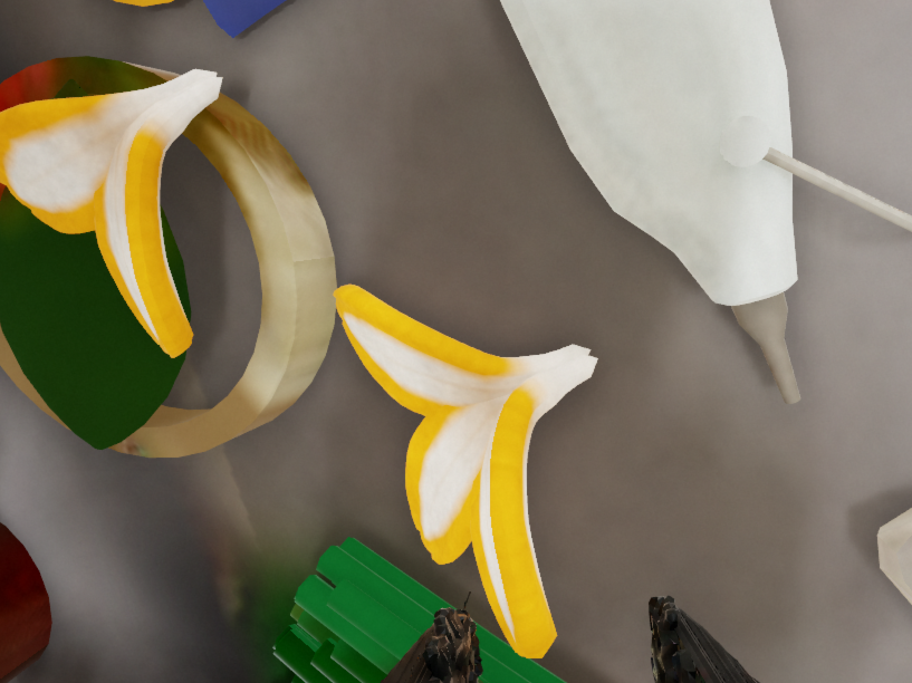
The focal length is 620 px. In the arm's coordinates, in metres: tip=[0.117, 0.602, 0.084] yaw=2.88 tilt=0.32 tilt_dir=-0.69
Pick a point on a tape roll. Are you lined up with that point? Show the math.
Tape roll: at (308, 265)
Spot straight below the gripper: (602, 541)
Gap right in the picture ~ -0.053 m
Gap up in the picture ~ 0.054 m
Picture right, in the arm's axes = (cos(yaw), sin(yaw)) = (cos(2.88), sin(2.88)) = (-0.966, 0.259)
Picture up, in the arm's axes = (-sin(yaw), cos(yaw)) = (-0.259, -0.966)
Move = gap right * picture right + gap up * picture up = -0.053 * (-0.966, 0.259) + 0.054 * (-0.259, -0.966) = (0.037, -0.066) m
Goal = tip + move = (0.117, 0.602) + (0.037, -0.066) = (0.154, 0.536) m
Length of the move = sqrt(0.037**2 + (-0.066)**2) = 0.076 m
Lined up (within 0.02 m)? 0.076 >= 0.02, so no
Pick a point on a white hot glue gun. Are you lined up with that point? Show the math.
White hot glue gun: at (721, 202)
Spot straight below the gripper: (602, 541)
Gap right in the picture ~ 0.021 m
Gap up in the picture ~ 0.061 m
Picture right, in the arm's axes = (cos(yaw), sin(yaw)) = (cos(2.88), sin(2.88)) = (-0.966, 0.259)
Picture up, in the arm's axes = (-sin(yaw), cos(yaw)) = (-0.259, -0.966)
Move = gap right * picture right + gap up * picture up = 0.021 * (-0.966, 0.259) + 0.061 * (-0.259, -0.966) = (-0.036, -0.053) m
Goal = tip + move = (0.117, 0.602) + (-0.036, -0.053) = (0.081, 0.549) m
Length of the move = sqrt((-0.036)**2 + (-0.053)**2) = 0.064 m
Lined up (within 0.02 m)? 0.064 >= 0.02, so no
